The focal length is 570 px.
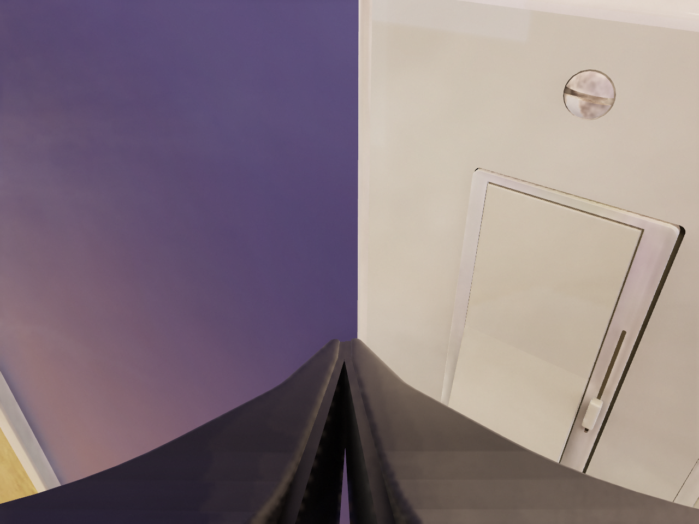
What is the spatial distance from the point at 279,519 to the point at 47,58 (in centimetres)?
18.1

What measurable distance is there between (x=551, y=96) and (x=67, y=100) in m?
0.15

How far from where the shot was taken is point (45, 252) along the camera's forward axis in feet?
0.84

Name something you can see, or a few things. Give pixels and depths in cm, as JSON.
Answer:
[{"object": "slider", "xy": [590, 423], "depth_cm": 10.2}]

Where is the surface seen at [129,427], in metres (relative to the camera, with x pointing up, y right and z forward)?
(-0.089, -0.119, 0.309)

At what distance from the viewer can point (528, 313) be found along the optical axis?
10.0cm

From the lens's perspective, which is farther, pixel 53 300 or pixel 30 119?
pixel 53 300

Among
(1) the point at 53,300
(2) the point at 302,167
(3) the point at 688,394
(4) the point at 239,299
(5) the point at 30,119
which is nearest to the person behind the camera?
(3) the point at 688,394

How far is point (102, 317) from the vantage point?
0.25m

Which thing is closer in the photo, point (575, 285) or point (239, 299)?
point (575, 285)

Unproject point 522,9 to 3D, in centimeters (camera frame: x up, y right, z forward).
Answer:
(3.4, 2.3, 7.7)

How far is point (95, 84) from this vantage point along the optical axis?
16.3cm

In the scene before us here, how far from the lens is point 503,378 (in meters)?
0.11

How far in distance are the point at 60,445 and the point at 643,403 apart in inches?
18.21

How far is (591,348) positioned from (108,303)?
7.95 inches

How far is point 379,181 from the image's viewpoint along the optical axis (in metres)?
0.11

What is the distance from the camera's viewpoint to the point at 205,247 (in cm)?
17.0

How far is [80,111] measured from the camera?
0.18 metres
